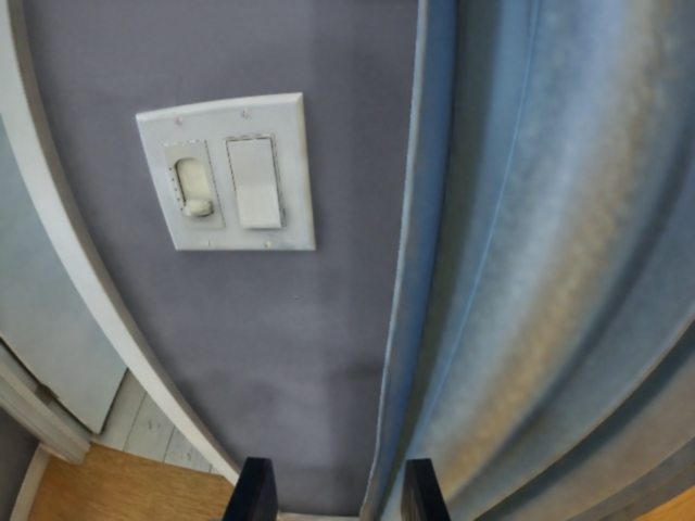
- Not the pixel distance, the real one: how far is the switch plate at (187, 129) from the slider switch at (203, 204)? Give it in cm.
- The real-world distance between the switch plate at (187, 129) and the slider switch at (203, 204) is approximately 5.4 centimeters.
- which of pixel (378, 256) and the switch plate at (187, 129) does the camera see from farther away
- For pixel (378, 256) versus the switch plate at (187, 129), the deeper object is pixel (378, 256).
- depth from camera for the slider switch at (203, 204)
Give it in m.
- Measured from the camera, the slider switch at (203, 204) is 0.231 meters away.
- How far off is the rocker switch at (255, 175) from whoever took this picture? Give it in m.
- From the lens, the rocker switch at (255, 175) is about 0.218 meters away.
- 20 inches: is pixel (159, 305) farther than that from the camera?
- No.
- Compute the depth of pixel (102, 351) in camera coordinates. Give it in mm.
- Seen from the camera, pixel (102, 351) lies at a depth of 1222 millimeters.
